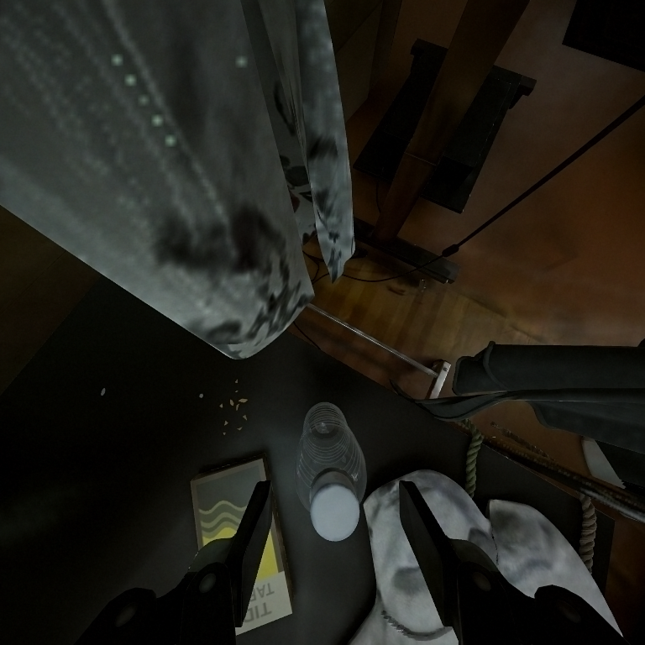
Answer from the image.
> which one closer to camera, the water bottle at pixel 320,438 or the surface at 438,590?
The surface at 438,590.
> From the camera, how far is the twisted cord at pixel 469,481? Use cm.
About 28.5 cm.
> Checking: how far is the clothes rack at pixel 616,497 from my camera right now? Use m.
About 0.217 m.
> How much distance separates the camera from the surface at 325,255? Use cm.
About 12.6 cm.
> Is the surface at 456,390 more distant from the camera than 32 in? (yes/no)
No.
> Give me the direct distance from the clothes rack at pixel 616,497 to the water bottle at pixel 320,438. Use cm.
About 34.5 cm.
